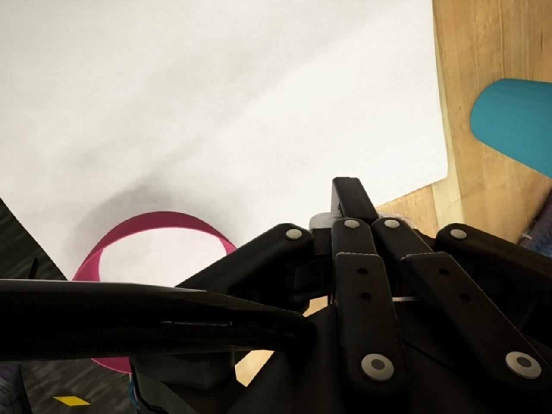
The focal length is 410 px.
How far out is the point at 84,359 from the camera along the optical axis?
5.170 feet

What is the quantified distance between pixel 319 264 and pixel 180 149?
0.17 metres

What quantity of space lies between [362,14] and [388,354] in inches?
9.65

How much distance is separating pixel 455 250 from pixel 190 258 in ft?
0.71

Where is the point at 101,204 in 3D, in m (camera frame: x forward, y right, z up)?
(0.266, -0.115, 0.002)

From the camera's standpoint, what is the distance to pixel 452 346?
82 millimetres

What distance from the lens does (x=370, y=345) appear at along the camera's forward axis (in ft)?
0.25

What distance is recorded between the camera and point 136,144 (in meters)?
0.26

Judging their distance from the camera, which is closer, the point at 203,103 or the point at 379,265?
the point at 379,265

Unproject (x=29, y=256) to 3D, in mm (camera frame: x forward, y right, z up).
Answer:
(1322, -802, -160)

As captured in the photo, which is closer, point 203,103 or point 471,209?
point 203,103

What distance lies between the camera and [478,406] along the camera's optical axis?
7.2 cm

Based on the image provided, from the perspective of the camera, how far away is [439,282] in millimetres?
92

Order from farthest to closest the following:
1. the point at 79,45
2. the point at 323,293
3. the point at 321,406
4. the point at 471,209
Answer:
the point at 471,209, the point at 79,45, the point at 323,293, the point at 321,406

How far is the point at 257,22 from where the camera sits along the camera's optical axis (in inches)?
9.85

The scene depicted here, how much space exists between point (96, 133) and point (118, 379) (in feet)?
5.59

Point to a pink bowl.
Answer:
(164, 220)

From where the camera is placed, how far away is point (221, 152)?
27.5 cm
